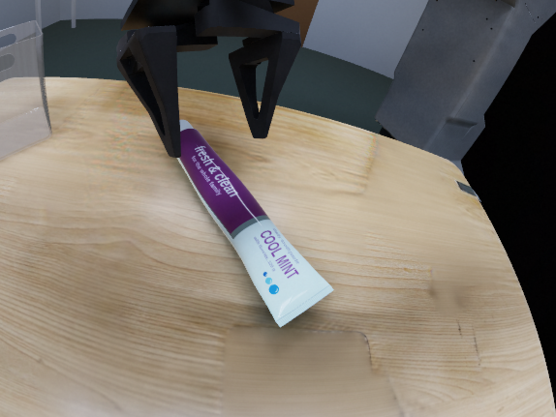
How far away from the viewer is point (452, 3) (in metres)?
0.37

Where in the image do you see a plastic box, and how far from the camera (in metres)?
(5, 104), 0.151 metres

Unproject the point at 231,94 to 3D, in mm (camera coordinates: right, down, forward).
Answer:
(-287, -705, 1618)

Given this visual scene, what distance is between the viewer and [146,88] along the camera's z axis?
154mm

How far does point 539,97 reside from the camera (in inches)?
37.21

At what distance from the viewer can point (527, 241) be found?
3.375ft

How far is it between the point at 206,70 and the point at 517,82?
2.01 metres

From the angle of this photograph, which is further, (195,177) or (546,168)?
(546,168)

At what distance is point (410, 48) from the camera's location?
0.49m

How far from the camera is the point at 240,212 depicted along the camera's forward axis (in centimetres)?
19.0

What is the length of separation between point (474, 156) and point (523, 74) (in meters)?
0.61

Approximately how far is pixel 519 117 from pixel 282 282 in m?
1.72

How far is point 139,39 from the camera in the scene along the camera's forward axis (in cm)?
10.5

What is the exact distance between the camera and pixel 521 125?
1.08 meters

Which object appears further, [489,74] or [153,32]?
[489,74]

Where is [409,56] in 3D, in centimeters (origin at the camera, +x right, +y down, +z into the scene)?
(28.3, -32.8, 49.9)

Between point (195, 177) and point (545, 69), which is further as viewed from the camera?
point (545, 69)

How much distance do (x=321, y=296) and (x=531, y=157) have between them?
159.4cm
